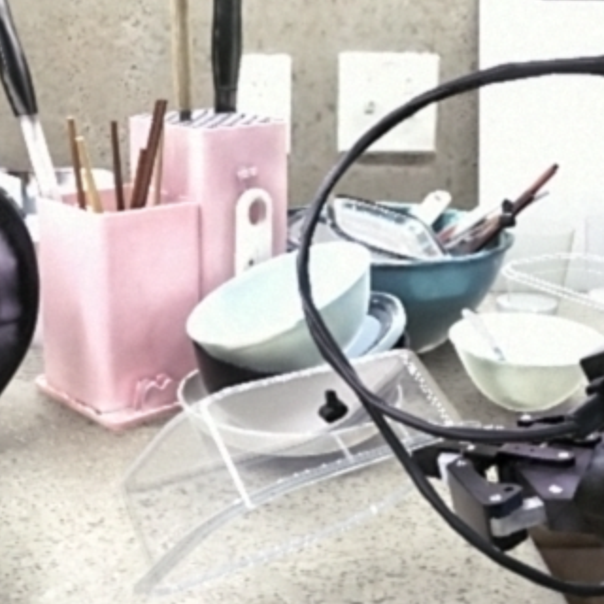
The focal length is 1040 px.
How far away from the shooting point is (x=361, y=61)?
47.82 inches

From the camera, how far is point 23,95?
84.1 centimetres

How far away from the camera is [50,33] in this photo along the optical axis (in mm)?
1184

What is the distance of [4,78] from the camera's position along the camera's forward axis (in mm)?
836

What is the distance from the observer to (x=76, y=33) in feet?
3.891

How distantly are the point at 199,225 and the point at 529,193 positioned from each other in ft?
1.218

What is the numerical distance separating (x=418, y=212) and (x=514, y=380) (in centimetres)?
34.5

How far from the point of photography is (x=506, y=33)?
3.934 feet

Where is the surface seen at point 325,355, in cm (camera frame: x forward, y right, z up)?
(43.8, 1.0, -2.2)

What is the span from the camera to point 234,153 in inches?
33.99

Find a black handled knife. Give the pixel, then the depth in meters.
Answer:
(223, 10), 0.892 meters

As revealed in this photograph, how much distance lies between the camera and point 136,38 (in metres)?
1.193

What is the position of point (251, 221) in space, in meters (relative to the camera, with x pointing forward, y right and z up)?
(0.893, -0.043, 0.070)
